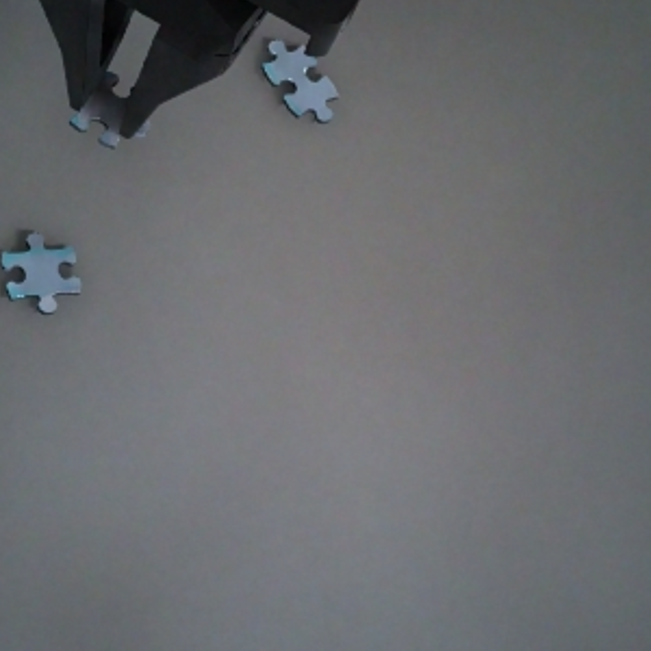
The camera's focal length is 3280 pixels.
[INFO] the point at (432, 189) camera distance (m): 0.963
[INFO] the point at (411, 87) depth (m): 0.976
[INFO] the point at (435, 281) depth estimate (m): 0.950
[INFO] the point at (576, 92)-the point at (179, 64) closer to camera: point at (179, 64)
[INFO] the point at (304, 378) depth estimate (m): 0.927
